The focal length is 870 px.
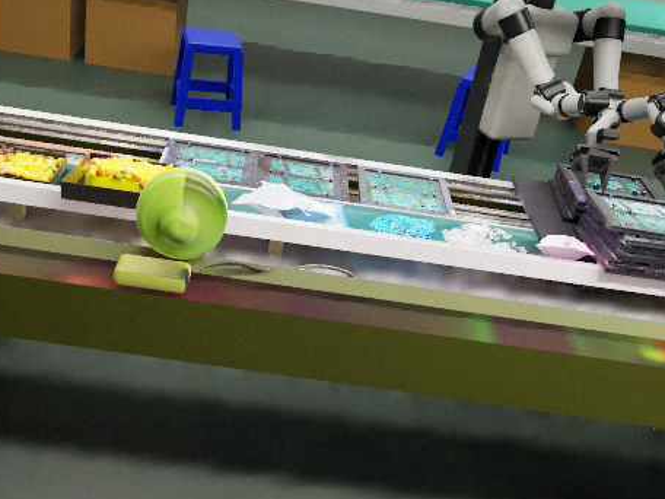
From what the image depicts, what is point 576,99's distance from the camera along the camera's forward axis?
227.3 centimetres

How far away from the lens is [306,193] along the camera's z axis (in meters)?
2.328

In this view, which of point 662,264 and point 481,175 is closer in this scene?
point 662,264

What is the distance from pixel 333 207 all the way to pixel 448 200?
421 mm

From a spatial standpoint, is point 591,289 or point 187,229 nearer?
point 187,229

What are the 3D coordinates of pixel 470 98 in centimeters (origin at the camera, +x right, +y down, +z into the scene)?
(45.4, -49.9, 291.8)

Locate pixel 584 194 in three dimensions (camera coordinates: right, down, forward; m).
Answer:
(0.681, -0.148, 2.403)

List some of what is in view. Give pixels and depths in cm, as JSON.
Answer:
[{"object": "conveyor workbench", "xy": [131, 129], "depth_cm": 249.2}, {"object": "circuit board tray", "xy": [623, 215], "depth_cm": 217.8}, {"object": "green fan", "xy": [178, 223], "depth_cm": 170.6}]

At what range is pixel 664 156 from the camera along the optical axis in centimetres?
226.3

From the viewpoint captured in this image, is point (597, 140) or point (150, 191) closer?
point (150, 191)

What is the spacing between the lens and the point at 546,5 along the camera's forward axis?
2.613 meters

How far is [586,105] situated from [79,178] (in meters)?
1.265

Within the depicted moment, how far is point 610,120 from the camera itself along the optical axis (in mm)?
2164

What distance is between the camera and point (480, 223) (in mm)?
2322

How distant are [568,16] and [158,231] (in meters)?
1.507

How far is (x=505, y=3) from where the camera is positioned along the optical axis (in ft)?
8.072

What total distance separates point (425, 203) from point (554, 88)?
0.488 m

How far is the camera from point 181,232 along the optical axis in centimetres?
171.6
